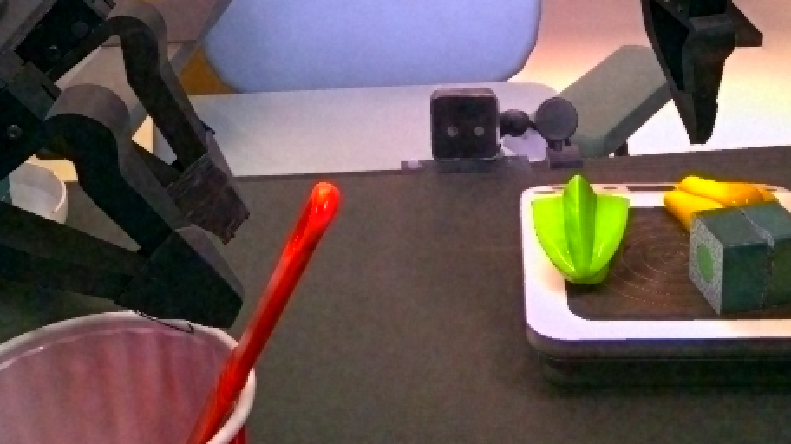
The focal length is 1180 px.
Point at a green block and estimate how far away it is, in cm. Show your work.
Location: (717, 245)
Edges: (726, 315), (730, 206)
Apparent span = √((730 − 726)² + (315 − 206)²) = 109 px
True span ≈ 5.2 cm
Distance from the camera = focal length × true span / apparent span = 1180 × 5.2 / 109 = 56.3 cm
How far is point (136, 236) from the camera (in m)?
0.300
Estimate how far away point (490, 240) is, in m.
0.685
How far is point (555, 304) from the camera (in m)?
0.555
